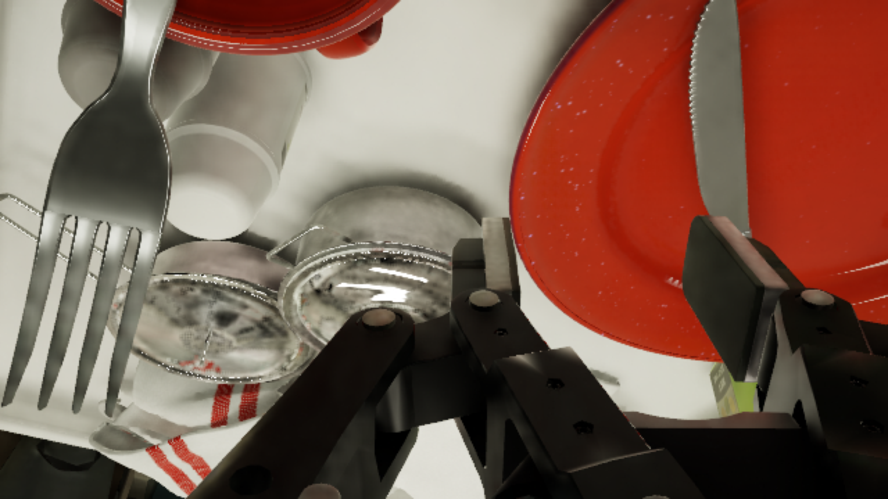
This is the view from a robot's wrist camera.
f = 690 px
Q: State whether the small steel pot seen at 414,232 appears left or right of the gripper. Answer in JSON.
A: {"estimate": "left"}
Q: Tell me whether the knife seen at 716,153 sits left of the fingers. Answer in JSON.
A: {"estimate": false}
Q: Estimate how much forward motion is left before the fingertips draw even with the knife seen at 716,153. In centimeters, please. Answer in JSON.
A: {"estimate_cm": 9.1}
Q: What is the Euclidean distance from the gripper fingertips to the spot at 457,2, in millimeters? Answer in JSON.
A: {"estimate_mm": 108}
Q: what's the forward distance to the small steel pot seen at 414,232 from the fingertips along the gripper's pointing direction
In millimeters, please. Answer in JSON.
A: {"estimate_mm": 99}
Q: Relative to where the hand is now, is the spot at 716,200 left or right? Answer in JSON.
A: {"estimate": "right"}
